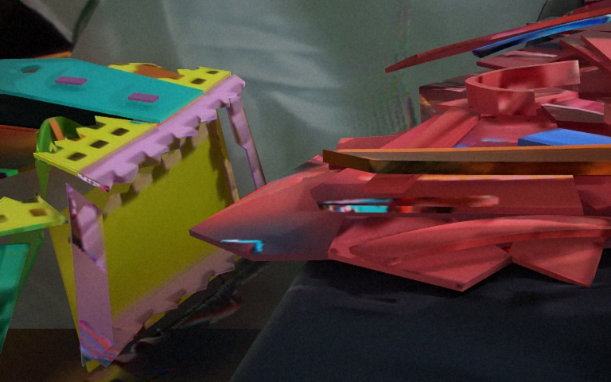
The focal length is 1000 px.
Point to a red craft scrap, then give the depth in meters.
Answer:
[583, 115], 0.326 meters

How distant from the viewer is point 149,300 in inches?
30.20

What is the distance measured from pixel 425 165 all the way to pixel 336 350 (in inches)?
2.57

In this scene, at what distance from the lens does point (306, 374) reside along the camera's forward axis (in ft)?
0.796

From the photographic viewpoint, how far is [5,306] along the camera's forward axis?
0.617 metres

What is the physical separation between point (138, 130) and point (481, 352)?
482 millimetres

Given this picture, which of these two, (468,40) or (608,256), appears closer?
(608,256)

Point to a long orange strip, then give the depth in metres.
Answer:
[581, 159], 0.277 metres

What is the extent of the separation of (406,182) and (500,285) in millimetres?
43

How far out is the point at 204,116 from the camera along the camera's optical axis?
717 mm

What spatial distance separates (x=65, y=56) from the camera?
32.62 inches

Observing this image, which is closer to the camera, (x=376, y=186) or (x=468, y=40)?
(x=376, y=186)

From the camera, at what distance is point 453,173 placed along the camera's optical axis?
11.26 inches

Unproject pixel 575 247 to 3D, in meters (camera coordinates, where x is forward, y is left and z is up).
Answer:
(0.275, -0.074, -0.016)

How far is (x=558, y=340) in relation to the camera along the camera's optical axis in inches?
9.54

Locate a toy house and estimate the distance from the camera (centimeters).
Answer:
(136, 226), 75.2 centimeters

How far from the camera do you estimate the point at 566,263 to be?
0.272 m

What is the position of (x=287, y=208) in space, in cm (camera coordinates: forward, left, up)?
(33.8, 0.6, -0.6)

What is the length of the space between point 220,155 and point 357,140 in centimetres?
47.2
